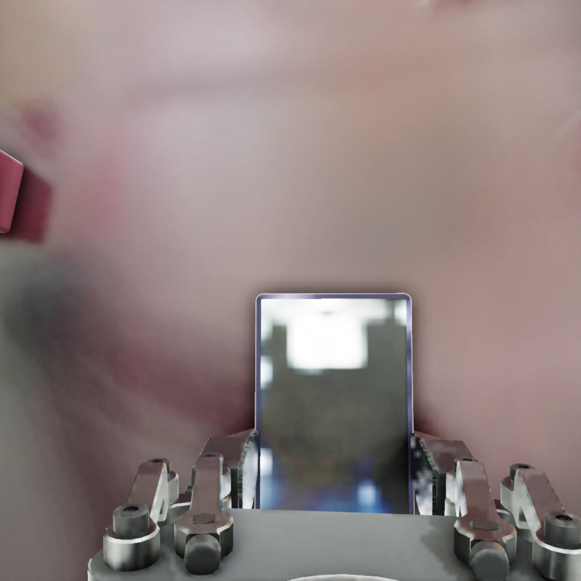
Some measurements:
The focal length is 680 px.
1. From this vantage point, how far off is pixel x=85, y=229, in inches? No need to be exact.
10 inches
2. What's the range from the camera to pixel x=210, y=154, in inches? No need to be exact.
10 inches
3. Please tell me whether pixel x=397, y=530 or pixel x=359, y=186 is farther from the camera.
Pixel x=359, y=186
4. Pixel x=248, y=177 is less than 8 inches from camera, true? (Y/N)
N
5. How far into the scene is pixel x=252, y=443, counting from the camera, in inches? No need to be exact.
8 inches
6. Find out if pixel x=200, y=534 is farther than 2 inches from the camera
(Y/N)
Y
